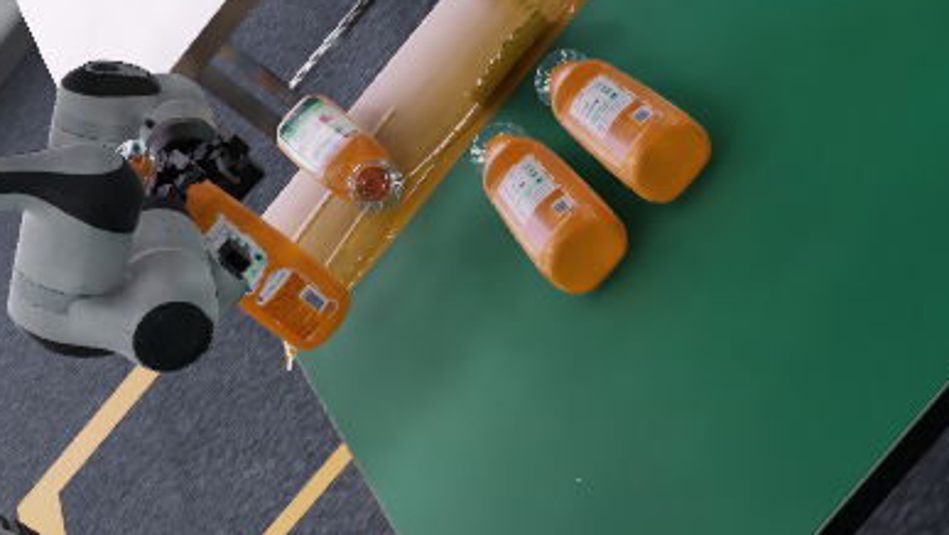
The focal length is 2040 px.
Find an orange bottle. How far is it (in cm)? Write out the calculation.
Location: (521, 177)
Endpoints: (517, 240), (580, 176)
Size in pixels = sqrt((580 - 517)^2 + (240 - 176)^2) = 90 px
Real size: about 8.5 cm
Depth = focal length * real size / size in pixels = 2040 * 8.5 / 90 = 192.7 cm
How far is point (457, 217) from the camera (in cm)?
219.6
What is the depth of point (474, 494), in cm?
186.2
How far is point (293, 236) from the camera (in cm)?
247.4
